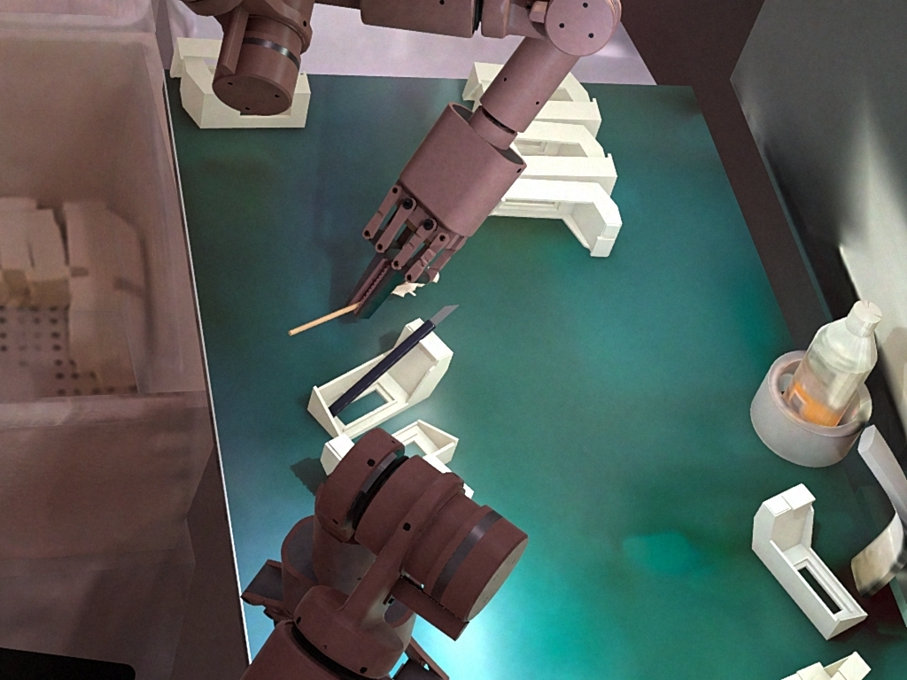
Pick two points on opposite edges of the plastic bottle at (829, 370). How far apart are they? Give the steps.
Real span ≈ 5.7 cm
Opposite edges: (804, 355), (859, 388)
Span in the image = √((859 - 804)² + (388 - 355)²) = 64 px
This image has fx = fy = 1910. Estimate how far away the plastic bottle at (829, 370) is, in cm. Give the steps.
Depth = focal length · real span / span in the image = 1910 · 5.7 / 64 = 170.1 cm
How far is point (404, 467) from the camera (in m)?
0.993
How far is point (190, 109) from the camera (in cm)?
185.6
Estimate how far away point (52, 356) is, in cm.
216.2
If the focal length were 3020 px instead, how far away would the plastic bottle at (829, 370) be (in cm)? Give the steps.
Depth = focal length · real span / span in the image = 3020 · 5.7 / 64 = 269.0 cm
